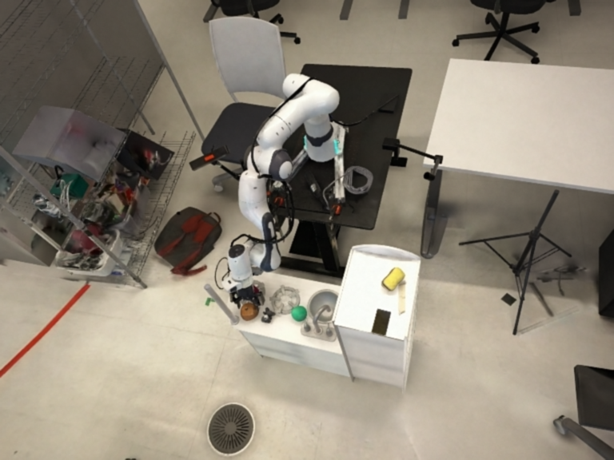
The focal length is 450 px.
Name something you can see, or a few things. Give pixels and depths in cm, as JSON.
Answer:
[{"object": "yellow plush", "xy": [390, 281], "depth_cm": 152.2}, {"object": "backpack", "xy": [176, 239], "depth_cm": 277.0}]

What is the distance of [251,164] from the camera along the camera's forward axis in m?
1.726

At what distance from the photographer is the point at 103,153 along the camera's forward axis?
228.9 centimetres

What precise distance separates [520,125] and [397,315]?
109.5 centimetres

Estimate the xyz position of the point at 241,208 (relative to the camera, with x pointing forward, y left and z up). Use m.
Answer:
(1.740, 0.255, 0.083)

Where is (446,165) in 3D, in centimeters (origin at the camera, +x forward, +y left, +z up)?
(192.4, -60.3, 27.8)

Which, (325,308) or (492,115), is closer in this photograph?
(325,308)

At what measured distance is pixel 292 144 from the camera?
218.5 cm

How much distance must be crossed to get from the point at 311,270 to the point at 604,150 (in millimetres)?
1508

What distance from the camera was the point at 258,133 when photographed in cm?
164.6

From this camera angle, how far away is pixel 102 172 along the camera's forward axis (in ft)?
7.463

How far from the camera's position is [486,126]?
200.5 cm

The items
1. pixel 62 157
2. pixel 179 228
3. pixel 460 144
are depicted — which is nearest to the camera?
pixel 460 144

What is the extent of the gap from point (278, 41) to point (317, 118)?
774 millimetres

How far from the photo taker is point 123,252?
2.714m

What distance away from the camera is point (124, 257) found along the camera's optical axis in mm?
2694

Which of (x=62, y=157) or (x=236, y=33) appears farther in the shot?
(x=236, y=33)

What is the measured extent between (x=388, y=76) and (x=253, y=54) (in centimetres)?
77.8
